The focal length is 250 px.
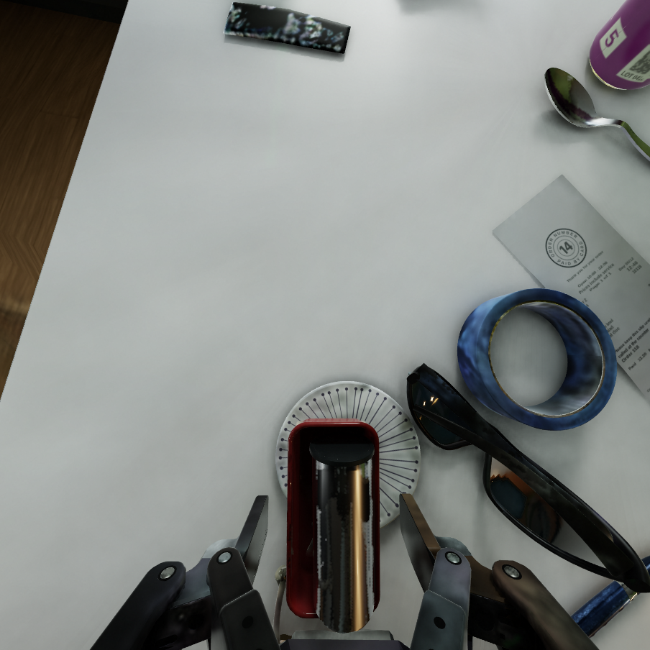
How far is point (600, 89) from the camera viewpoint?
0.22 metres

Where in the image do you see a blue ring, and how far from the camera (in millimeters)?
[569, 407], 174 millimeters

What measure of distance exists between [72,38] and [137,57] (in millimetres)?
1584

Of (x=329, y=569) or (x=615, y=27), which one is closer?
(x=329, y=569)

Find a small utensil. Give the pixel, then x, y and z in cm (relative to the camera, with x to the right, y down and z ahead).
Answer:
(561,83), at (20.0, -20.5, 20.6)

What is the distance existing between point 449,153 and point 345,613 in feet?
1.02

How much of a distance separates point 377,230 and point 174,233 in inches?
6.57

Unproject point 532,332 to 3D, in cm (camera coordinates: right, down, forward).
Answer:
(16.2, 0.6, 19.8)

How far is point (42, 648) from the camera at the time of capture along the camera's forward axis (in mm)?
180

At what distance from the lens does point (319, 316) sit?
0.20 metres

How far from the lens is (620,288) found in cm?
20.0

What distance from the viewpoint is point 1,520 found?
0.613ft

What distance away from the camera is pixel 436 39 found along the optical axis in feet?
0.72

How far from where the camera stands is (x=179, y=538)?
0.19 metres

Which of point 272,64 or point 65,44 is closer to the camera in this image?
point 272,64

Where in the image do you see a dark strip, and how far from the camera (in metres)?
(305,29), 0.216 metres

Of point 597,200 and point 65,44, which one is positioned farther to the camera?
point 65,44

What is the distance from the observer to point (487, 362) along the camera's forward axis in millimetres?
171

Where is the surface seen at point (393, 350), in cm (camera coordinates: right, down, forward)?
(5.3, 1.9, 19.7)

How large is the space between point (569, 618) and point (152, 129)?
368 millimetres

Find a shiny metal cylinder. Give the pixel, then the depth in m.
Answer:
[343, 502], 0.126 m
